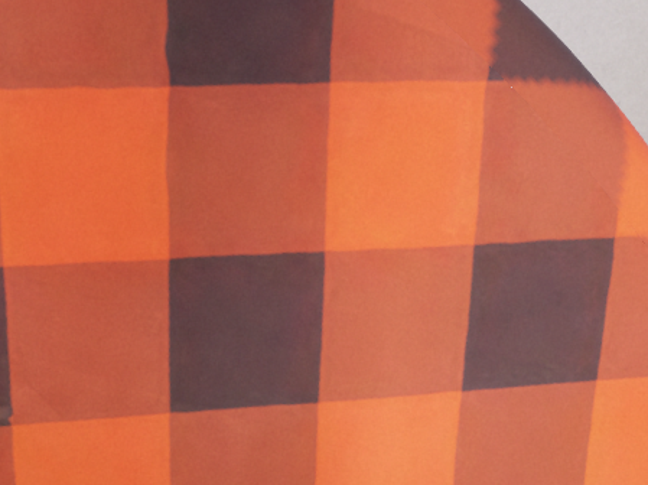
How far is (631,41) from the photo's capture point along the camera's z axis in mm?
1095

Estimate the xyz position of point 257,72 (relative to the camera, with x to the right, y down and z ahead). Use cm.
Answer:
(-1.7, -4.0, 20.5)

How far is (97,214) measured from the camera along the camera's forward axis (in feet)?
0.642

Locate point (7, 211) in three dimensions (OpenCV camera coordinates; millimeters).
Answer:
(-75, -8, 189)

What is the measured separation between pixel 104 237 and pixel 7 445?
0.059 meters

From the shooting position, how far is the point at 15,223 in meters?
0.190

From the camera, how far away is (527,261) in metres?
0.235

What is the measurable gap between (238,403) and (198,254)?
0.135ft

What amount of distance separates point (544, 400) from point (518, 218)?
0.171 feet

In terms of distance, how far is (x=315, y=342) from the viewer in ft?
0.715

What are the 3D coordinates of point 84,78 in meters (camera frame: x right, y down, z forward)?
(-0.056, -0.038, 0.192)

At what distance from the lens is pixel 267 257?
0.211 meters

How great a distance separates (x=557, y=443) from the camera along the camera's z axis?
24.5cm

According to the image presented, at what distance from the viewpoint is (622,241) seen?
0.797ft

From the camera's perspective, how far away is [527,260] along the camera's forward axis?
235mm
